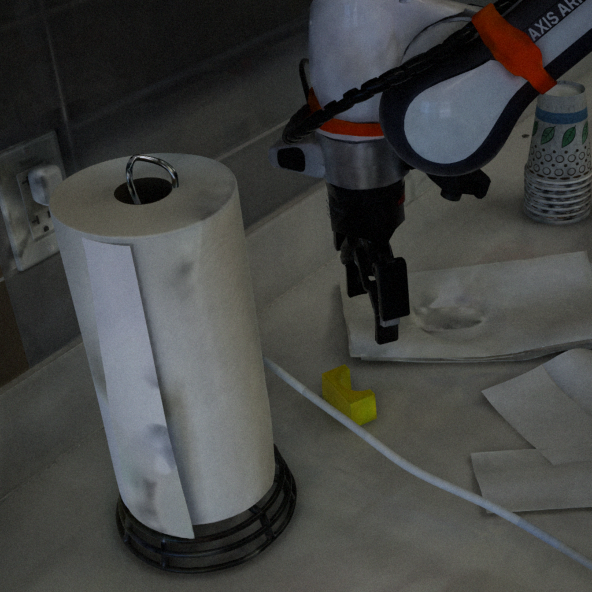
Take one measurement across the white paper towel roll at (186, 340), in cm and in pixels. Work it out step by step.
Actual size: about 13.6 cm
Endpoints: (89, 365), (257, 323)
Apparent size = sqrt((257 - 89)^2 + (365 - 323)^2) = 173 px
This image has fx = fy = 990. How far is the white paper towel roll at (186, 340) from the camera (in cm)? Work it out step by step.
Distance = focal length * actual size / apparent size = 990 * 13.6 / 173 = 77.8 cm
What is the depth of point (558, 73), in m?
0.724
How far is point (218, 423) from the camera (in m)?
0.781
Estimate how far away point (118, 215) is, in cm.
71.0
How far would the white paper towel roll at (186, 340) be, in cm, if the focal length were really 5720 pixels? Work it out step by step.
Distance = focal length * actual size / apparent size = 5720 * 13.6 / 173 = 449.7 cm
